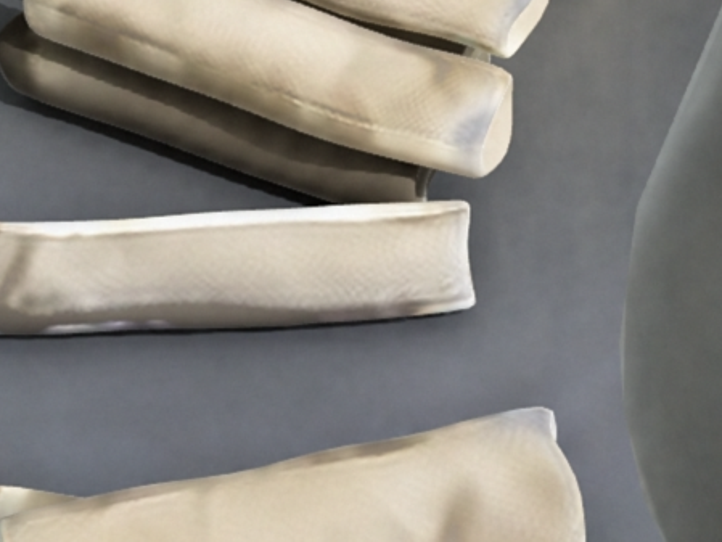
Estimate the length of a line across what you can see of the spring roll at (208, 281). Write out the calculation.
True size ~ 2.2 cm
Edge pixels: (205, 214), (211, 327)
Size in the image = sqrt((211 - 205)**2 + (327 - 214)**2) = 113 px
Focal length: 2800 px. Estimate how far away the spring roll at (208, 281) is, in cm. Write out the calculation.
Distance = focal length * true size / size in the image = 2800 * 2.2 / 113 = 54.5 cm
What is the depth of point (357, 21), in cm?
55.1
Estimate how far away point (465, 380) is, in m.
0.528
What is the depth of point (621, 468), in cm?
51.3
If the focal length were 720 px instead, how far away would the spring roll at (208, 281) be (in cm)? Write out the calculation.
Distance = focal length * true size / size in the image = 720 * 2.2 / 113 = 14.0 cm
